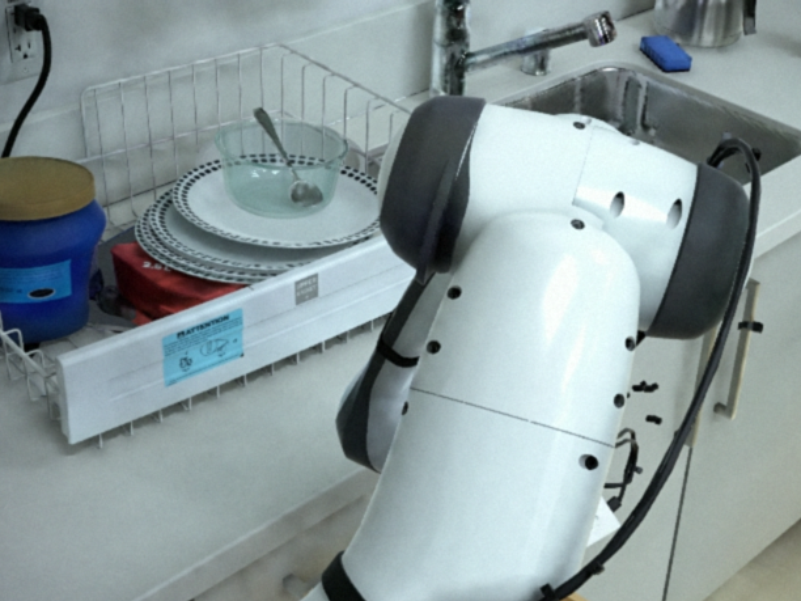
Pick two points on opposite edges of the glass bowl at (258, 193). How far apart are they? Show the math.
True size ≈ 14.0 cm
Edges: (221, 168), (341, 168)
Size in the image = 341 − 221 = 120 px
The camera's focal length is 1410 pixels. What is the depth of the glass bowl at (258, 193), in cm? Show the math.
Distance = focal length × true size / size in the image = 1410 × 14.0 / 120 = 164.5 cm
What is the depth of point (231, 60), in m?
1.906
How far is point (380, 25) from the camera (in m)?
2.094
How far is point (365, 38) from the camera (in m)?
2.083
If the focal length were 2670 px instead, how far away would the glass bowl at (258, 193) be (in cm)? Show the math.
Distance = focal length × true size / size in the image = 2670 × 14.0 / 120 = 311.5 cm
